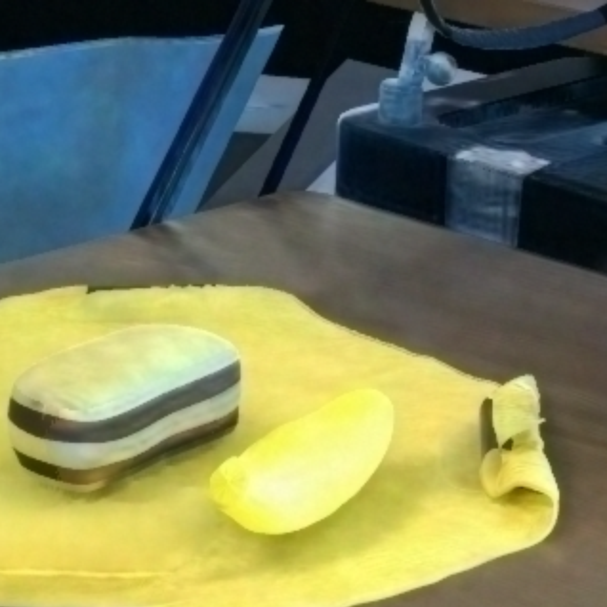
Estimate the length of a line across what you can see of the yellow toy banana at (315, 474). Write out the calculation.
Real size ~ 3.1 cm
Edges: (284, 425), (337, 508)
Size in the image = sqrt((337 - 284)**2 + (508 - 425)**2) = 98 px
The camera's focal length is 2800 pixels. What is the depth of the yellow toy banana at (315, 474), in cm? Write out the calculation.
Distance = focal length * real size / size in the image = 2800 * 3.1 / 98 = 88.6 cm
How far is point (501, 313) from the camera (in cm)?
110.8
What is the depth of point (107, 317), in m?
1.082
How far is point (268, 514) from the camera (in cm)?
86.0
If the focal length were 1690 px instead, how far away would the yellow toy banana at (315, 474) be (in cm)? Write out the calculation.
Distance = focal length * real size / size in the image = 1690 * 3.1 / 98 = 53.5 cm
